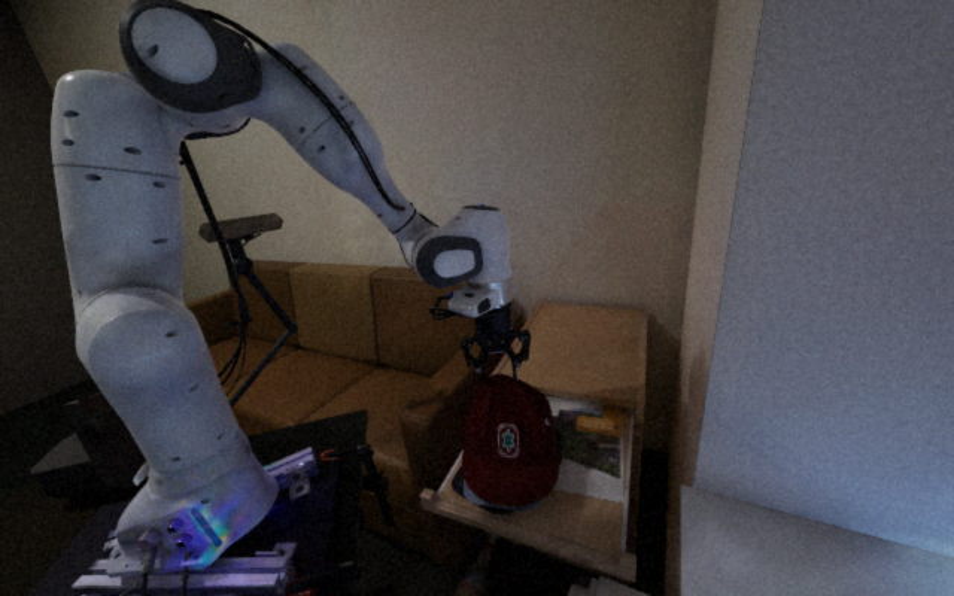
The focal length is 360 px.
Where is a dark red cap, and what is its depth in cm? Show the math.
Location: (525, 464)
Edge pixels: (465, 440), (556, 440)
Size in the image = 556 - 465 = 91 px
True size ≈ 17.9 cm
Distance from the camera = focal length * true size / size in the image = 360 * 17.9 / 91 = 70.8 cm
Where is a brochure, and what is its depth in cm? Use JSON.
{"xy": [602, 459], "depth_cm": 75.2}
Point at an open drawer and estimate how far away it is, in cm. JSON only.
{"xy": [586, 523], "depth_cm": 63.1}
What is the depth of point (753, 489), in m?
0.54
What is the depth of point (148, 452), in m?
0.48
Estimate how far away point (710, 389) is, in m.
0.51
